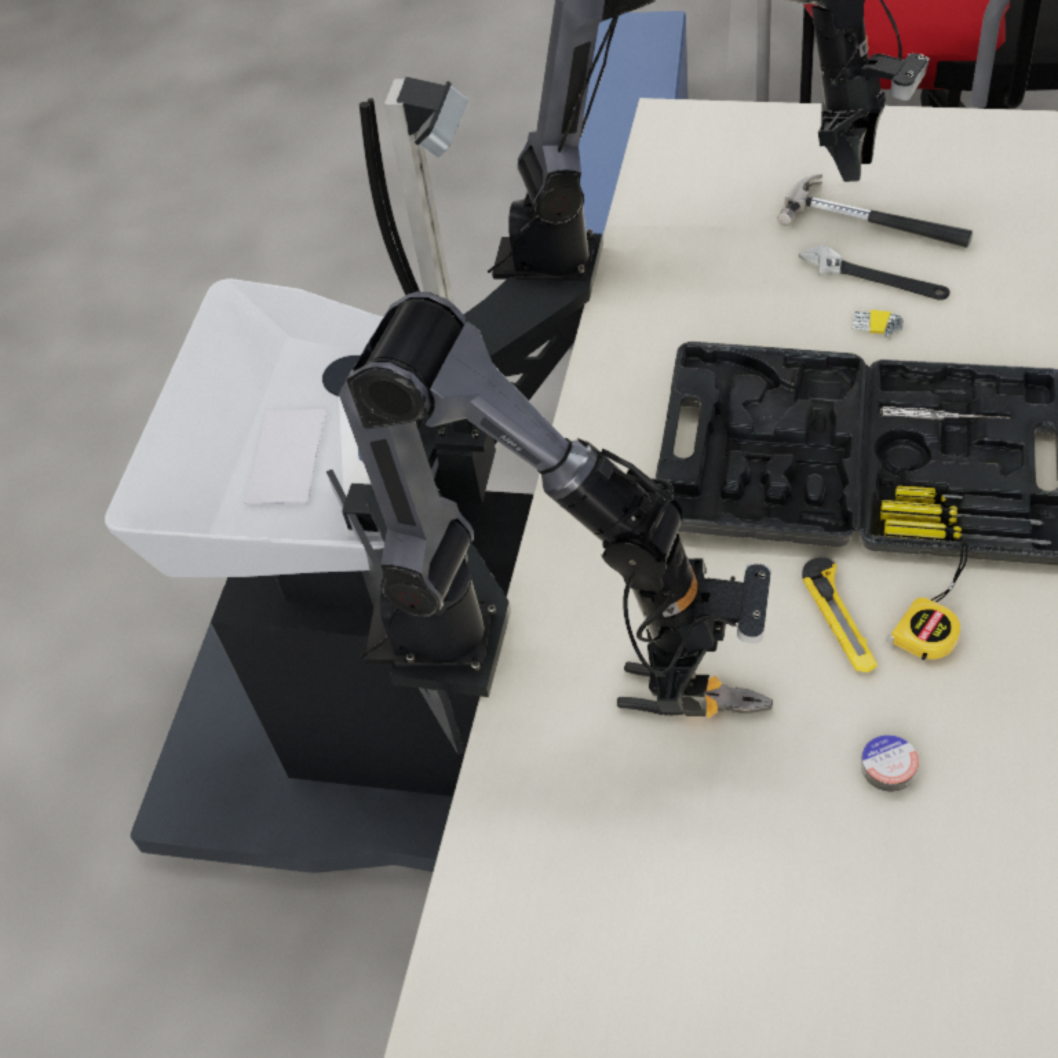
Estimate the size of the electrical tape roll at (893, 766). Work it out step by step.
Actual size ~ 5.5 cm
Opposite edges: (889, 735), (889, 792)
Apparent size = 792 - 735 = 57 px
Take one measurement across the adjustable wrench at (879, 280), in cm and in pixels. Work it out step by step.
Actual size ~ 18.4 cm
Opposite edges: (799, 253), (938, 300)
Apparent size = sqrt((938 - 799)**2 + (300 - 253)**2) = 147 px
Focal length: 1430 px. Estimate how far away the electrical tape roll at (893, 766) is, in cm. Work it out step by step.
Depth = focal length * actual size / apparent size = 1430 * 5.5 / 57 = 138.0 cm
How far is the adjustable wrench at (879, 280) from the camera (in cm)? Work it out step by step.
Depth = focal length * actual size / apparent size = 1430 * 18.4 / 147 = 179.0 cm
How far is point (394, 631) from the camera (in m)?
1.433
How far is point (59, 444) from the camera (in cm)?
282.0
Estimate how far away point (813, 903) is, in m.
1.286
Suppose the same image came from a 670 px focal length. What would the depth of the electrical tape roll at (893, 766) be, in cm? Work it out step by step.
Depth = focal length * actual size / apparent size = 670 * 5.5 / 57 = 64.6 cm
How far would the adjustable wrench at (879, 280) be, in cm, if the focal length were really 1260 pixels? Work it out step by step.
Depth = focal length * actual size / apparent size = 1260 * 18.4 / 147 = 157.7 cm
